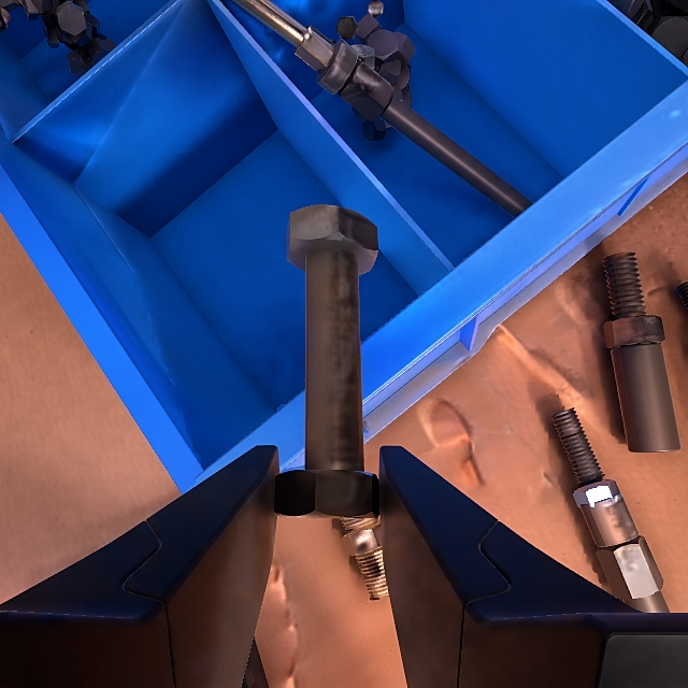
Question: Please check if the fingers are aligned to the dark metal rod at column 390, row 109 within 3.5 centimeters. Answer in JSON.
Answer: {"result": false}

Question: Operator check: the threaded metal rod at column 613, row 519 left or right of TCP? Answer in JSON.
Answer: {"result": "right"}

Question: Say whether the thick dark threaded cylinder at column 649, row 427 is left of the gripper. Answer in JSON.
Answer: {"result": false}

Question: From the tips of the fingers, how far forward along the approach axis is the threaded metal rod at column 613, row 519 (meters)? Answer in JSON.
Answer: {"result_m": 0.127}

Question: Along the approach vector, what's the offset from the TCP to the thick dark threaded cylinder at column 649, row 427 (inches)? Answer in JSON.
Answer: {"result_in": 5.6}

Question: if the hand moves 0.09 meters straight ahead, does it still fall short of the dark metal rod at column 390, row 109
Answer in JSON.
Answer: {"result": true}

